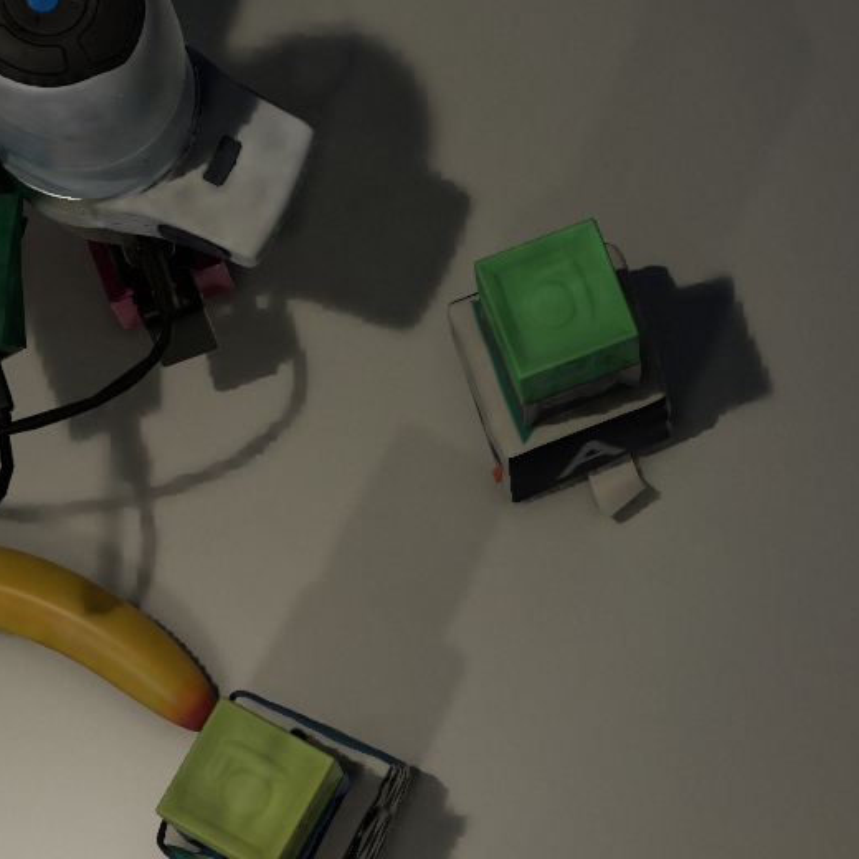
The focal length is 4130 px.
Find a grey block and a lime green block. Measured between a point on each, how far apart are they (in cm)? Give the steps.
Grey block: pixel (560, 405), depth ~ 179.6 cm
Lime green block: pixel (261, 765), depth ~ 167.0 cm
Gap across the image ~ 18.8 cm
Depth gap = 179.6 - 167.0 = 12.6 cm
Total distance = sqrt(gap across the image**2 + depth gap**2) = sqrt(18.8**2 + 12.6**2) = 22.6 cm
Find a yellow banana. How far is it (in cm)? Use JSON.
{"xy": [65, 597], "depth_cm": 183.4}
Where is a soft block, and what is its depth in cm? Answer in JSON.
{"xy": [598, 435], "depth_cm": 181.1}
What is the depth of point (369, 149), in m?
1.91
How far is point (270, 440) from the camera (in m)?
1.88
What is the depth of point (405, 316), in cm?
189.3
